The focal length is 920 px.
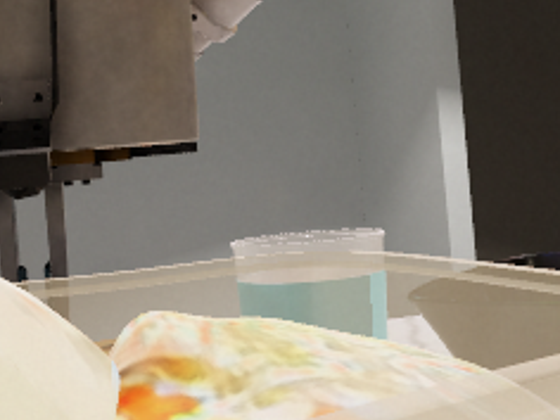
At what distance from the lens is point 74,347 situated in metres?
0.20

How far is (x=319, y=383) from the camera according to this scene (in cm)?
23.6

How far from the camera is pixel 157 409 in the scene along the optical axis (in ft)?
0.78

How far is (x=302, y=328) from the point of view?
10.67 inches

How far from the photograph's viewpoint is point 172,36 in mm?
408

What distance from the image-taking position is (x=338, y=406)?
22.5 cm

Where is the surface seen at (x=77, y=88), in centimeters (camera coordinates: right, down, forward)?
(-8.9, -5.3, 39.9)

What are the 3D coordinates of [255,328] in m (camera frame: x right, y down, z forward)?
(-0.008, 0.035, 0.271)

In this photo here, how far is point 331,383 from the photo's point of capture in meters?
0.23

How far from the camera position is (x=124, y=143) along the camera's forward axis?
40.5 cm

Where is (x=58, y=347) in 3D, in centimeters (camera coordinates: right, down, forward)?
(-4.8, 3.0, 19.7)

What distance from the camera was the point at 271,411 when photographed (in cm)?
22.8
